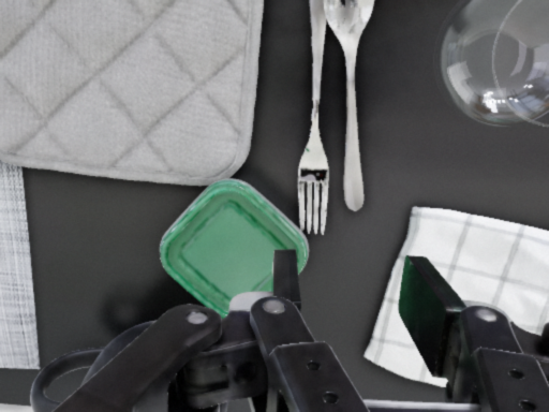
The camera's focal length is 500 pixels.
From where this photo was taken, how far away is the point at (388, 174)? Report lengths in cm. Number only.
36.5
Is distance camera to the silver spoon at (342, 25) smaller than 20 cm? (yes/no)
No.
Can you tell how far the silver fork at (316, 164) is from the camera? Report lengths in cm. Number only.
36.5
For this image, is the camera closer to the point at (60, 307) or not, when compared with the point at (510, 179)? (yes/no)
No.
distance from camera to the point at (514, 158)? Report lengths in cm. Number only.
35.6
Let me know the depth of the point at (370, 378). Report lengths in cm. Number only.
41.4
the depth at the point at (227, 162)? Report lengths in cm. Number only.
36.3
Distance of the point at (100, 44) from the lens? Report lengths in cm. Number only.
34.5
